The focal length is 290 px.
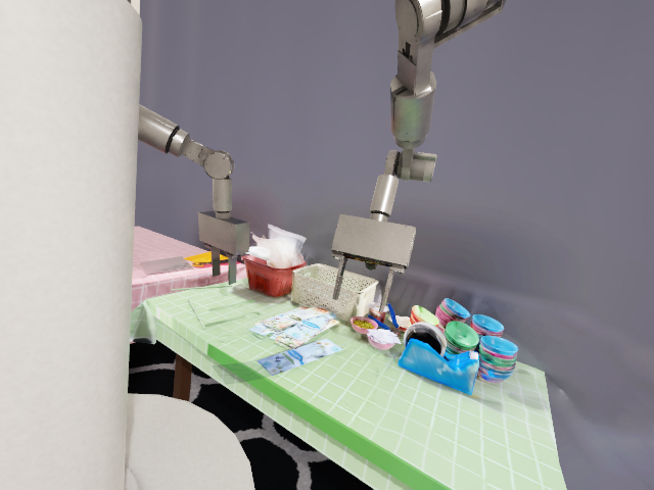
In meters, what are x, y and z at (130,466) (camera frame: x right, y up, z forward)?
(-0.308, -0.346, 0.456)

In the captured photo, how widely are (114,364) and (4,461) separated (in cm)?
10.0

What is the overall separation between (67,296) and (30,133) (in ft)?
0.444

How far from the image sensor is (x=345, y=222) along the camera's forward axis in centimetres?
64.2

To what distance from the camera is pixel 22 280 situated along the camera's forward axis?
23.5cm

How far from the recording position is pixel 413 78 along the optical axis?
0.432 m

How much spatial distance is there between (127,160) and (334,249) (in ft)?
1.376

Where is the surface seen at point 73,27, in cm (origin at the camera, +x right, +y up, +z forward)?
(-19.4, 16.7, 22.3)

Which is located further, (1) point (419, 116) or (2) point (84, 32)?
(1) point (419, 116)

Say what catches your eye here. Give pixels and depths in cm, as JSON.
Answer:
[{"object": "blue floral packet", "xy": [301, 355], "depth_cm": 64.4}, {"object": "bowl", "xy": [499, 346], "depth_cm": 70.4}, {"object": "blue tape dispenser", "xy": [436, 361], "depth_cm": 65.2}]

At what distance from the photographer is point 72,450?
0.289 metres

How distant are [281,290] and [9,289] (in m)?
0.789

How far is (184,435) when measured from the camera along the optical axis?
0.524m

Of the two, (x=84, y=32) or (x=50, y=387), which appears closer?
(x=84, y=32)

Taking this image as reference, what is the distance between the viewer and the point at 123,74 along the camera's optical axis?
265mm

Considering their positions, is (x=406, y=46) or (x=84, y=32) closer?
(x=84, y=32)

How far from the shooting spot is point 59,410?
0.272 m

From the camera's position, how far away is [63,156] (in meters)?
0.235
